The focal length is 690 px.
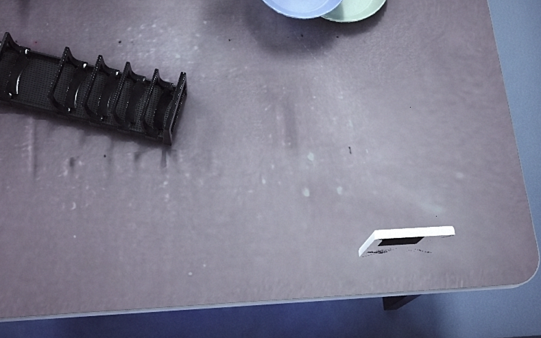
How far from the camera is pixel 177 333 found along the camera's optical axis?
191.8 cm

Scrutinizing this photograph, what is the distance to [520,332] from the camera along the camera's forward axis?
6.547ft

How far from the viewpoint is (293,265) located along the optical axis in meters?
1.236

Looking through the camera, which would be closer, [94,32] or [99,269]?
[99,269]

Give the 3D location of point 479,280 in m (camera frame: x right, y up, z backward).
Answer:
(0.379, -0.203, -1.254)

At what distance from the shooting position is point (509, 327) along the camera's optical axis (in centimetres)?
199.9

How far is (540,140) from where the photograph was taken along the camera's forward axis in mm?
2214

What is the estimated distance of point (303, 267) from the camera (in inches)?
48.67

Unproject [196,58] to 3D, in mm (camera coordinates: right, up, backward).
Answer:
(-145, 215, -1361)

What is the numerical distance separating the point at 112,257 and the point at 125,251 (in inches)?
0.99

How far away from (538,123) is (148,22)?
1.402m

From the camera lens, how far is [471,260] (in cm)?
126.6

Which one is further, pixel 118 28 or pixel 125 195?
pixel 118 28

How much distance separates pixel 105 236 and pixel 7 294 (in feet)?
0.617

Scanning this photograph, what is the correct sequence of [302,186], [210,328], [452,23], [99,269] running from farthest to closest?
1. [210,328]
2. [452,23]
3. [302,186]
4. [99,269]

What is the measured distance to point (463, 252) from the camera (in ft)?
4.165

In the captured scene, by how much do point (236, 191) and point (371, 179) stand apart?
0.836ft

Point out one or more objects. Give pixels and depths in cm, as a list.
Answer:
- black plate rack (71, 81): 130.0 cm
